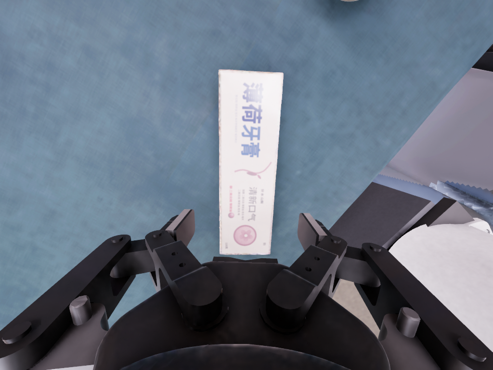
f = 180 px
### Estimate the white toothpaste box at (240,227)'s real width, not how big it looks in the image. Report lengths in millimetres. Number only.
60

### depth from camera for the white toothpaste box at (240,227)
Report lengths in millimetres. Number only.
203

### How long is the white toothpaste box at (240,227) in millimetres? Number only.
192

